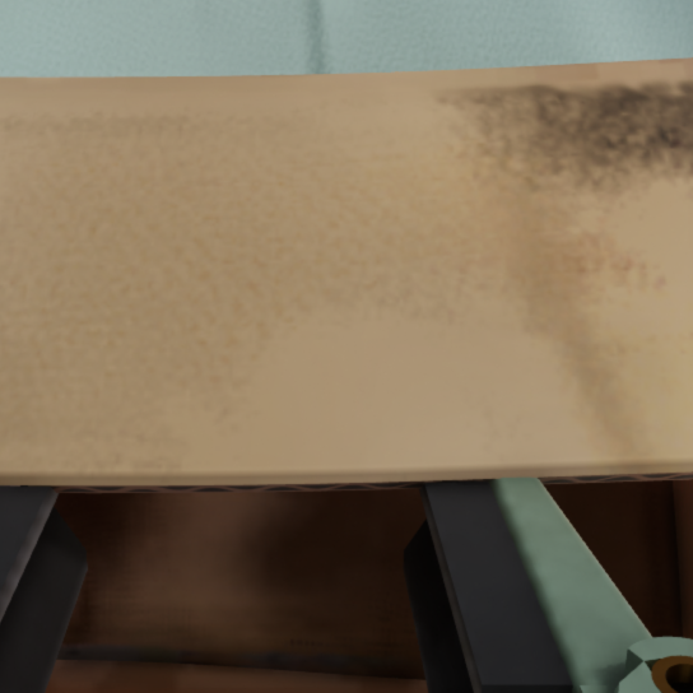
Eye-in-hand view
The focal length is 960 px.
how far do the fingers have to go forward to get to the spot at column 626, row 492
11.5 centimeters forward.

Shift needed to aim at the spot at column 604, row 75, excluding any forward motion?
About 5.0 centimeters right and 5.4 centimeters up.

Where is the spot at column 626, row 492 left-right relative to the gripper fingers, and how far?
Best guess: 9.7 centimeters right.

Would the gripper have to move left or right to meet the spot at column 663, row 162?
Should be right.

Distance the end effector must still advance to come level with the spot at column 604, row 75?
1.9 centimeters forward.

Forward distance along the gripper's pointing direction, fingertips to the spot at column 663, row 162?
1.0 centimeters along the approach axis.

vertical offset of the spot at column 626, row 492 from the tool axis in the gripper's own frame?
Go 6.3 centimeters down.

